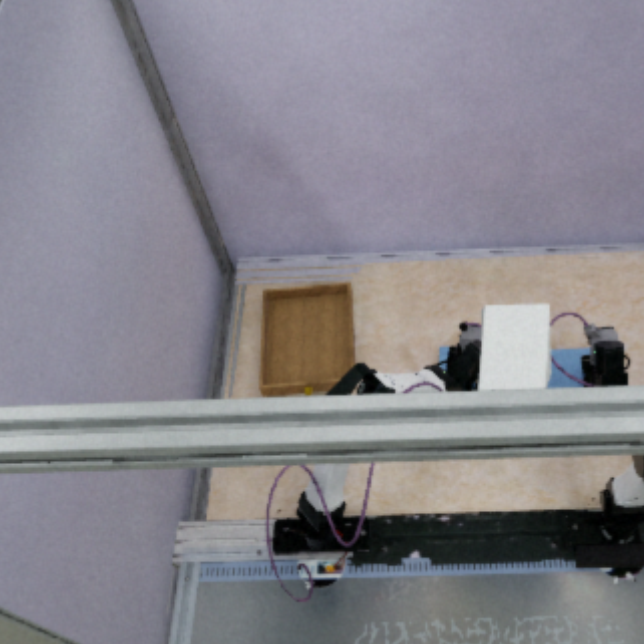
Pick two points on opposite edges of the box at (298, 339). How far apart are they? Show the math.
True size ≈ 23.3 cm
Opposite edges: (261, 341), (354, 337)
Apparent size = sqrt((354 - 261)^2 + (341 - 337)^2) = 93 px
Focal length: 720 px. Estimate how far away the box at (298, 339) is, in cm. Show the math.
Distance = focal length * true size / apparent size = 720 * 23.3 / 93 = 180.4 cm
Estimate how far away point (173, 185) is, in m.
1.586
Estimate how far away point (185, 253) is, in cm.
165.2
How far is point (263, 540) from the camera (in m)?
1.519
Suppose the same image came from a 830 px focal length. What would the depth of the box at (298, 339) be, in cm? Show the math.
Distance = focal length * true size / apparent size = 830 * 23.3 / 93 = 207.9 cm
